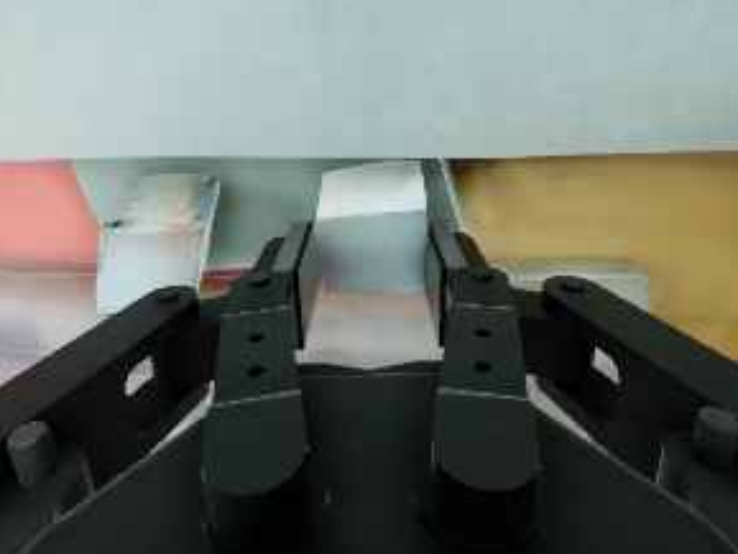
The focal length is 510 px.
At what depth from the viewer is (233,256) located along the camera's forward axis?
181 millimetres

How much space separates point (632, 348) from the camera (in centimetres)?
9.2

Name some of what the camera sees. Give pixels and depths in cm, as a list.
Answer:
- white foam cube (391,220): 13.9 cm

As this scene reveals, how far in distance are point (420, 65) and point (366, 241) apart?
5.0 cm

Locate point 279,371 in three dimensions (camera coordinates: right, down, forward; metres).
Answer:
(-0.014, 0.012, 0.080)

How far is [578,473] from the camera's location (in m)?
0.071

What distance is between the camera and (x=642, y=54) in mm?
122

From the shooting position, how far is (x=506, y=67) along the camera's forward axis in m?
0.123

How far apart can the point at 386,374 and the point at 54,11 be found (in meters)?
0.112

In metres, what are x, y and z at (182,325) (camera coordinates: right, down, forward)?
(-0.039, 0.008, 0.108)

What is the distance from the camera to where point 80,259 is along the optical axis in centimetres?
18.8

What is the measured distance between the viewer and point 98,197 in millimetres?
162

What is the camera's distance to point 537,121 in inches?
5.30
